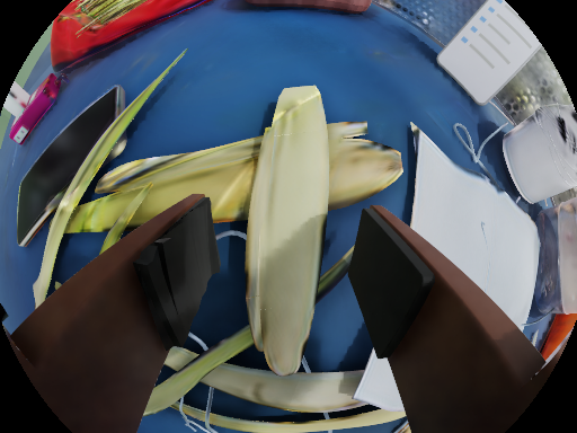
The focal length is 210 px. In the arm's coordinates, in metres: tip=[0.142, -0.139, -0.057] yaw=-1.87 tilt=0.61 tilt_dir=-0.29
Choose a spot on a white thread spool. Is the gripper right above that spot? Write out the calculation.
White thread spool: at (524, 180)
Where the gripper would land: (284, 243)
Offset right in the image ≈ 0.206 m
Offset up in the image ≈ 0.056 m
Image right, in the arm's axes = (cos(yaw), sin(yaw)) = (cos(-1.87), sin(-1.87)) = (-0.295, -0.956)
Image up, in the arm's axes = (-sin(yaw), cos(yaw)) = (0.956, -0.295)
Move = offset right × image right + offset up × image up = 0.206 × (-0.295, -0.956) + 0.056 × (0.956, -0.295) = (-0.007, -0.213) m
Goal = tip + move = (0.142, -0.139) + (-0.007, -0.213) = (0.135, -0.352) m
Length of the move = √((-0.007)² + (-0.213)²) = 0.213 m
Lined up (within 0.02 m)? 0.213 ≥ 0.02, so no
